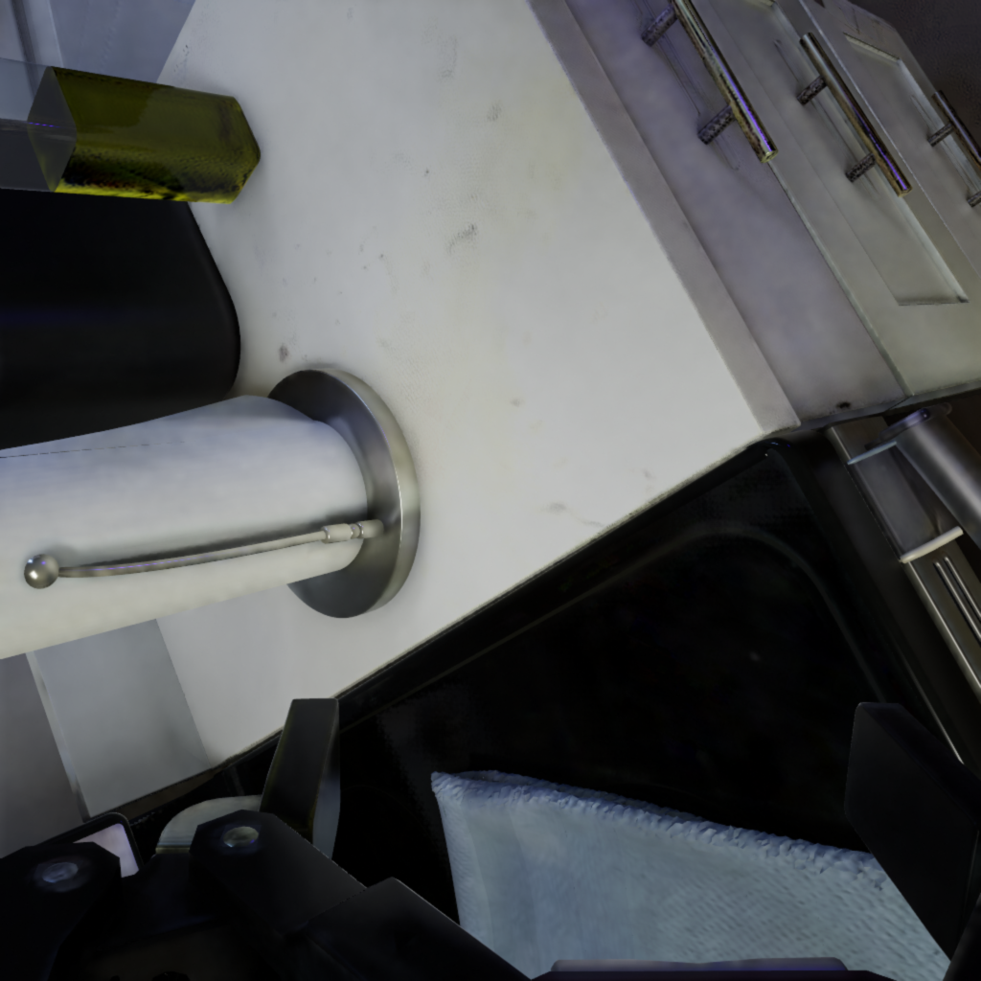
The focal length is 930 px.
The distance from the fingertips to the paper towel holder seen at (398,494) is 412 millimeters.
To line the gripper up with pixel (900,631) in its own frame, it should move 167 millimeters right and 69 millimeters down.
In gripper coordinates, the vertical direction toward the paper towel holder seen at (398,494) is down.
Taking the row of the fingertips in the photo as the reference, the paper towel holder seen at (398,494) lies above it.
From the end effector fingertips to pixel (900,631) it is 274 millimeters.
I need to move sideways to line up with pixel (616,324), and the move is 62 millimeters right.
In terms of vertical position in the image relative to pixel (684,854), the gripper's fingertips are further up.
